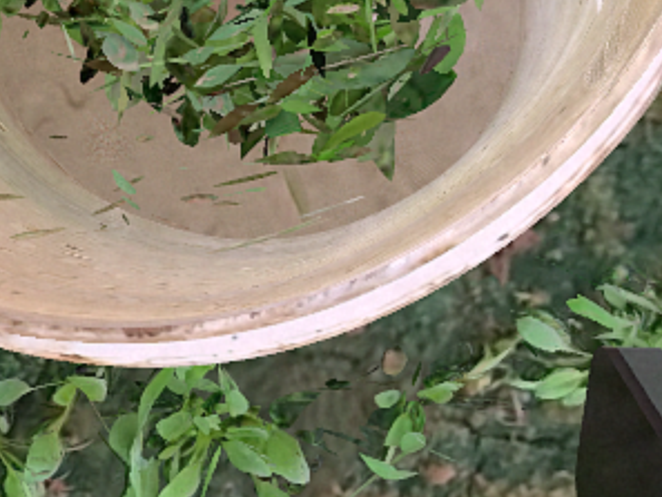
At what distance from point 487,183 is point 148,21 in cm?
18.8

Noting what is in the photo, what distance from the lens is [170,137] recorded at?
0.51 metres

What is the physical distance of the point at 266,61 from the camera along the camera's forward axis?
46.5 centimetres

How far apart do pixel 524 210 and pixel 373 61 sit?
208 mm

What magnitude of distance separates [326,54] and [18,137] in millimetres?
124

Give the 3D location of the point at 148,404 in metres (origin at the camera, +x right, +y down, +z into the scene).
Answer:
(-0.083, 0.071, 0.568)

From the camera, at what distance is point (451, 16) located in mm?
468

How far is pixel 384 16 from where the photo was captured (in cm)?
45.8

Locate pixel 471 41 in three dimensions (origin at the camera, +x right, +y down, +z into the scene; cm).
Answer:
(5.3, -7.9, 49.6)

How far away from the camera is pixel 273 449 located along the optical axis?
23.29 inches

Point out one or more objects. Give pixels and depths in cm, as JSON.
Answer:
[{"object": "pulled green weeds", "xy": [351, 59], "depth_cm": 46.3}]

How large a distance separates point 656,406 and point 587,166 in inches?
5.97

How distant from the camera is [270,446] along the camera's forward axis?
1.945 ft

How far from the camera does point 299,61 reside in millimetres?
470

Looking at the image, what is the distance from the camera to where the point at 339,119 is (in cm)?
46.8
